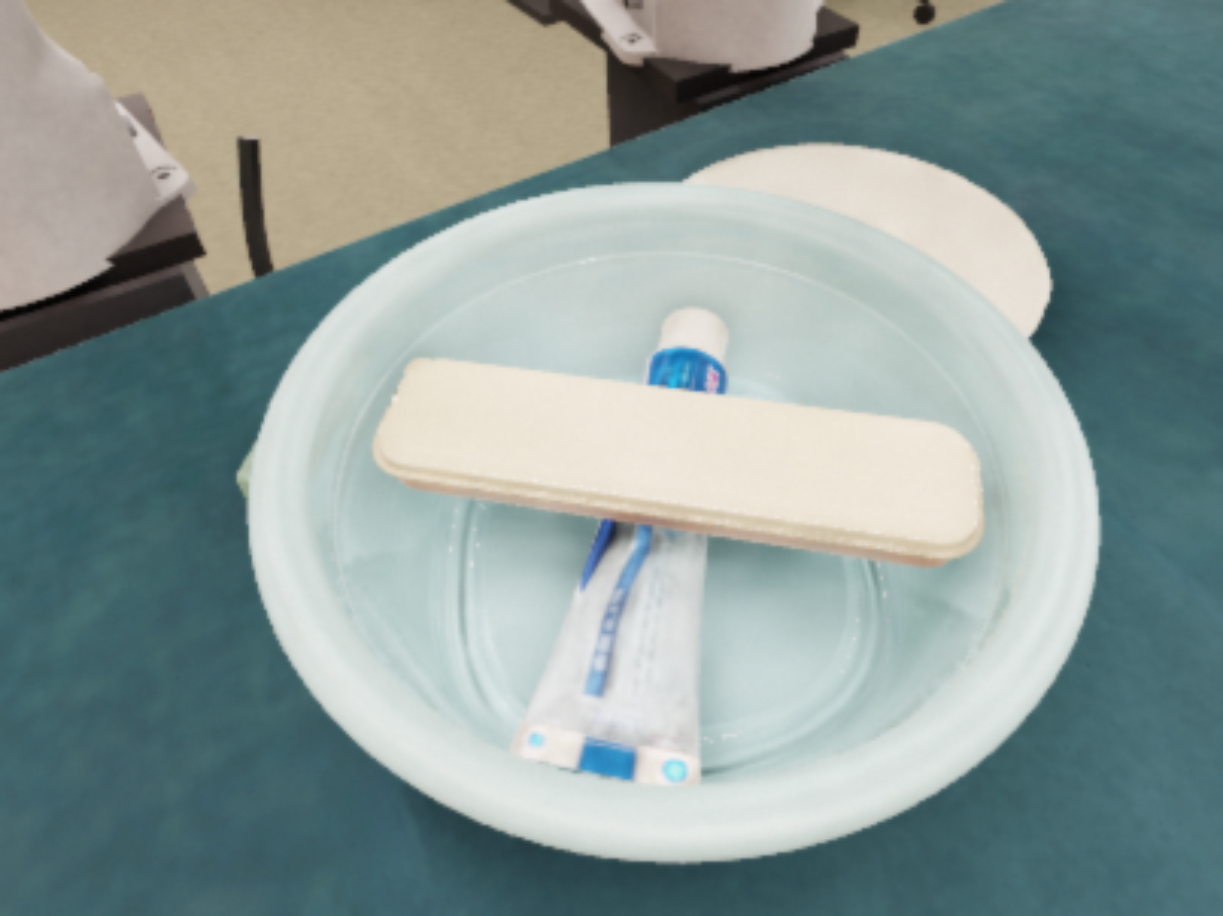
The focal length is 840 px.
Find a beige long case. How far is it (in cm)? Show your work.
Location: (526, 429)
Endpoints: (382, 417), (982, 502)
Size in the image = √((982 - 382)² + (502 - 417)²) = 606 px
True size ≈ 20.1 cm
Distance from the camera = focal length · true size / size in the image = 840 · 20.1 / 606 = 27.9 cm
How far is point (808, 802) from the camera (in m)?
0.184
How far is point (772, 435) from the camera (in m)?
0.283
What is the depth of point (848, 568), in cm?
32.5
